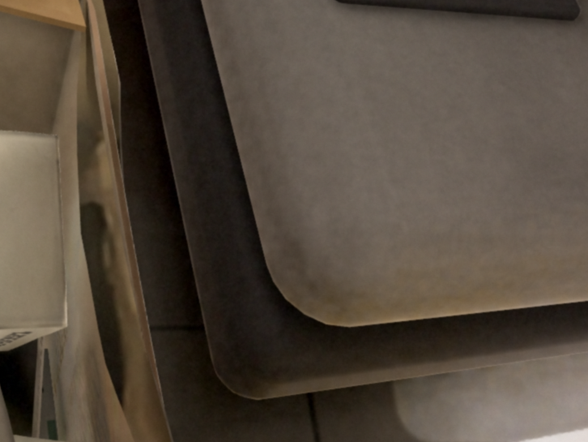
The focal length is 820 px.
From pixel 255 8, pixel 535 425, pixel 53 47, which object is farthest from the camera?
pixel 535 425

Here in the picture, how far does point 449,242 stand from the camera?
0.347m

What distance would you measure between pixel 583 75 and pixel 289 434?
256 millimetres

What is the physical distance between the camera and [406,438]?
50.8 centimetres

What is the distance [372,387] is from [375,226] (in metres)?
0.210

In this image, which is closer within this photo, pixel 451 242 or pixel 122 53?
pixel 451 242

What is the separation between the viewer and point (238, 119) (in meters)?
0.391

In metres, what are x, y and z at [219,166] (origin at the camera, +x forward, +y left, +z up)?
(0.424, 0.039, 0.028)

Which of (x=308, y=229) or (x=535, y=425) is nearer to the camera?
(x=308, y=229)

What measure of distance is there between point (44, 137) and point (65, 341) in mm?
127

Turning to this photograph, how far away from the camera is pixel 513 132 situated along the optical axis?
0.382 meters

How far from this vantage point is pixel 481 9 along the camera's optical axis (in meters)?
0.413

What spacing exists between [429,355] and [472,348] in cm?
2.7

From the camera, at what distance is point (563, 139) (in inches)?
15.47

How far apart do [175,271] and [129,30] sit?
18.9 cm

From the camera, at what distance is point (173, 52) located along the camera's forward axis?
46.2cm

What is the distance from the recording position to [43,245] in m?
0.271

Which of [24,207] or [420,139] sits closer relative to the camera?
[24,207]

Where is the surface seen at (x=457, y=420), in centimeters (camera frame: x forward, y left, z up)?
(52.8, -10.4, -12.7)

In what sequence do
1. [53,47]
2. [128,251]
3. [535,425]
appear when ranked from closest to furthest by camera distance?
[128,251]
[53,47]
[535,425]

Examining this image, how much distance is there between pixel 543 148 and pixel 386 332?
0.116 m

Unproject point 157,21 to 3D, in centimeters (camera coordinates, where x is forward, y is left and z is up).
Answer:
(48.0, 8.0, 11.7)

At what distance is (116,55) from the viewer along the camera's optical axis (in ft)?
1.861
